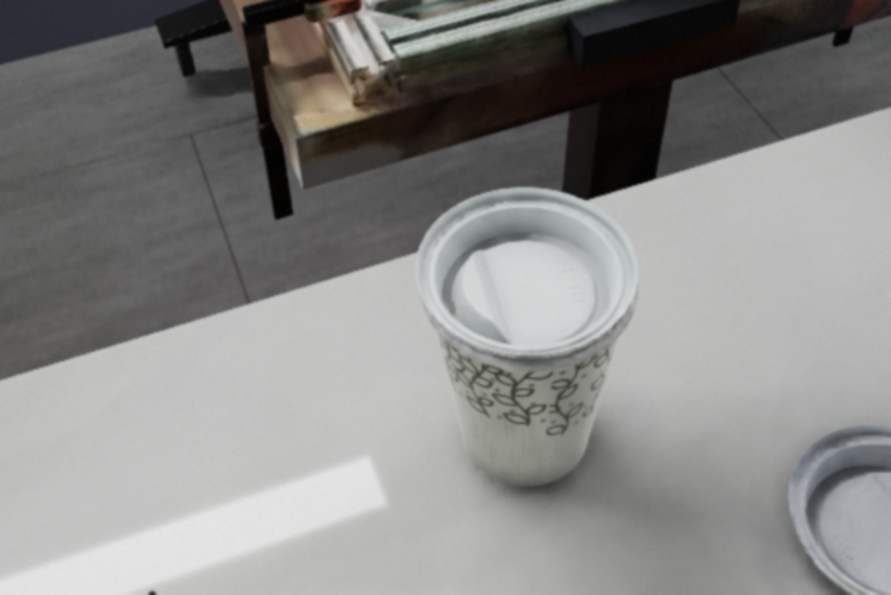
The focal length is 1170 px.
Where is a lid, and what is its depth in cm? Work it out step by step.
Location: (550, 260)
Edge pixels: (415, 274), (637, 274)
Span in the image = 637 - 415 = 222 px
True span: about 9.2 cm
Distance = focal length * true span / span in the image = 1170 * 9.2 / 222 = 48.5 cm
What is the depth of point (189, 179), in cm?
193.8
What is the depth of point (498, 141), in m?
1.967
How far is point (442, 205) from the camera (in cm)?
186.8
